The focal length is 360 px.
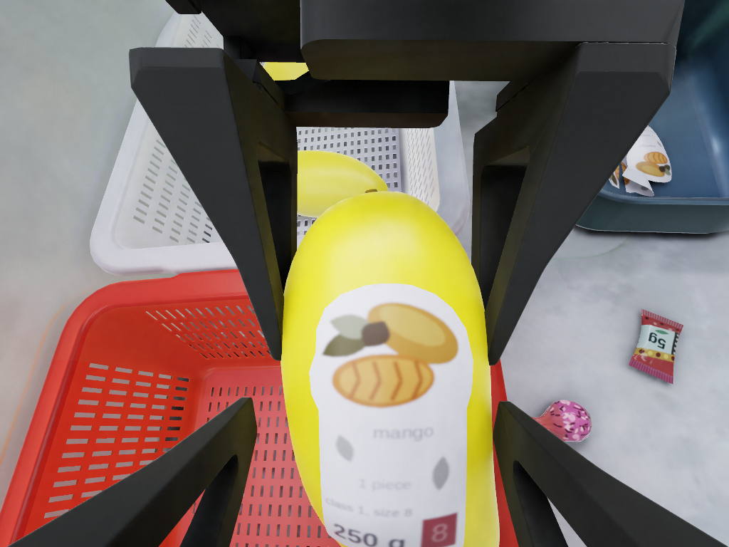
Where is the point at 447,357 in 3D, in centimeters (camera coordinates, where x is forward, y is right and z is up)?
(8.9, 2.0, -2.1)

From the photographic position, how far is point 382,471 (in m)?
0.09

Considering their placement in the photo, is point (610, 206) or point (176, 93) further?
point (610, 206)

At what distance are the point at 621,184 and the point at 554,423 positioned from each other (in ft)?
0.72

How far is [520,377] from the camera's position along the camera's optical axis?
27.6 cm

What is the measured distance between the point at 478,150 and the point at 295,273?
7.7 cm

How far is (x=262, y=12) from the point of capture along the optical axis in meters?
0.10

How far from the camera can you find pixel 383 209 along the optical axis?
0.10 metres

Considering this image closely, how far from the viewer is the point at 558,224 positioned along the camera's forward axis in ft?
0.27

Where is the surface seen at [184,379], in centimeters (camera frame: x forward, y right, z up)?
(31.7, -15.9, -9.3)

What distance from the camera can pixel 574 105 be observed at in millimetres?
69

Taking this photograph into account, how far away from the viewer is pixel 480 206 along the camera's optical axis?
0.12m

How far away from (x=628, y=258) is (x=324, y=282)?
30.8 cm

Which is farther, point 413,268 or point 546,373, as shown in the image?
point 546,373

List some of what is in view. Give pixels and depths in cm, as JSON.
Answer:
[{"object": "red plastic basket", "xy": [107, 311], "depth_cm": 23.6}, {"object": "red candy packet", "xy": [651, 357], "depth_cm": 26.0}, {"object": "yellow mango", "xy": [414, 253], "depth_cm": 9.3}, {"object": "white plastic basket", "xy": [116, 226], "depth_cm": 26.2}, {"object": "white sticker", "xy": [640, 186], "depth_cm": 31.6}]

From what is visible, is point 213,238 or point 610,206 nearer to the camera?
point 610,206

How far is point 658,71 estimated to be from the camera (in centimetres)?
6.6

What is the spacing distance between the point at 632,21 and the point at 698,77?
41.9 centimetres
